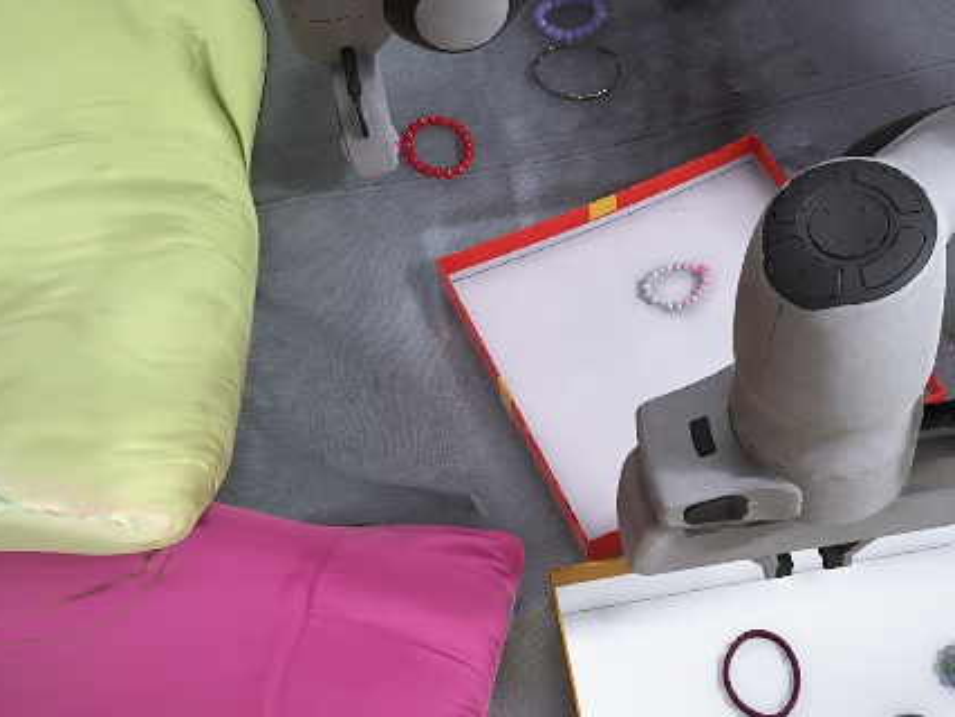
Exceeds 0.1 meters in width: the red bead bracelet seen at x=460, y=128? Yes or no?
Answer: no
